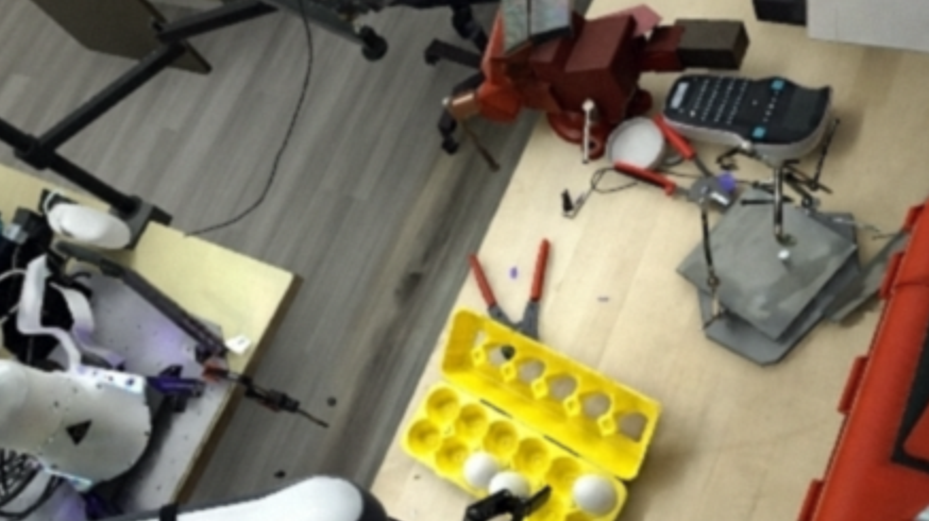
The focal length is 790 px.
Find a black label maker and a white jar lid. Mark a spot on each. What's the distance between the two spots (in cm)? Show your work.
Black label maker: pixel (704, 111), depth ~ 102.4 cm
White jar lid: pixel (632, 147), depth ~ 108.5 cm
Offset in the image plane ~ 9.2 cm
Depth offset = 108.5 - 102.4 = 6.1 cm
Distance = sqrt(offset in the image plane**2 + depth offset**2) = sqrt(9.2**2 + 6.1**2) = 11.0 cm
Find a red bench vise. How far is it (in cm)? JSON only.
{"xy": [558, 39], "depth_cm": 102.3}
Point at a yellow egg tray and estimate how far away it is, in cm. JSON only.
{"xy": [449, 415], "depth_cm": 104.0}
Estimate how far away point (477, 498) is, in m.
0.988
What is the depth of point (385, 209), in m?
2.395
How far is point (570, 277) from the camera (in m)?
1.055
